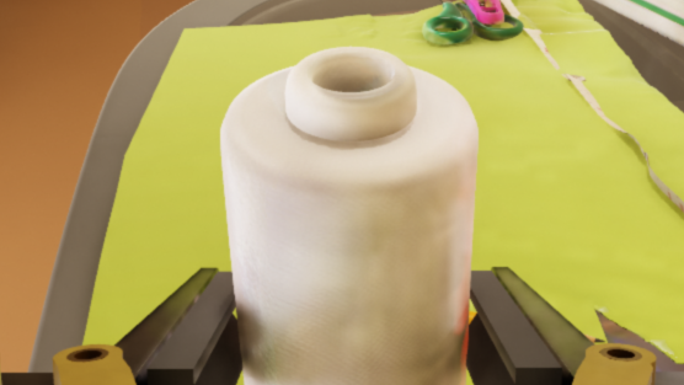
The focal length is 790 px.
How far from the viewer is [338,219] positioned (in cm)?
13.7

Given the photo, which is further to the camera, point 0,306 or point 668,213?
point 0,306

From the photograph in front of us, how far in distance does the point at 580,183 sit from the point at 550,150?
3.3 cm

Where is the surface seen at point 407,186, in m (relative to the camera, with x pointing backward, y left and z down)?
(-0.136, -0.011, -0.001)

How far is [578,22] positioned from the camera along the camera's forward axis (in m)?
0.534

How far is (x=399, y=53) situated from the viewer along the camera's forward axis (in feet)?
1.672

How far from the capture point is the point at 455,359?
0.568 ft

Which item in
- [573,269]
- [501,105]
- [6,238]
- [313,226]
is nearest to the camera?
[313,226]

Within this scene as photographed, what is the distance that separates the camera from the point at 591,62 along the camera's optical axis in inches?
19.11

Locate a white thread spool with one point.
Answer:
[326,209]

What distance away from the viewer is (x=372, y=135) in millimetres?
143

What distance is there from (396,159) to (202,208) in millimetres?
246

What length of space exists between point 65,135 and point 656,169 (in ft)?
5.743

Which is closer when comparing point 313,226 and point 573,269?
point 313,226

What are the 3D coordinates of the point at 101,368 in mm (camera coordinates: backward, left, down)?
(-113, 34, 25)

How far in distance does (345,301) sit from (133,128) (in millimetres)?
322

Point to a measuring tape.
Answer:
[680,204]

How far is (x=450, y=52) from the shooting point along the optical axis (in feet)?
1.668

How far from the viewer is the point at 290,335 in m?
0.156

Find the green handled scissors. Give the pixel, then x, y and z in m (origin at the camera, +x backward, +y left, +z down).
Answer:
[469, 21], at (-0.532, -0.086, -0.116)
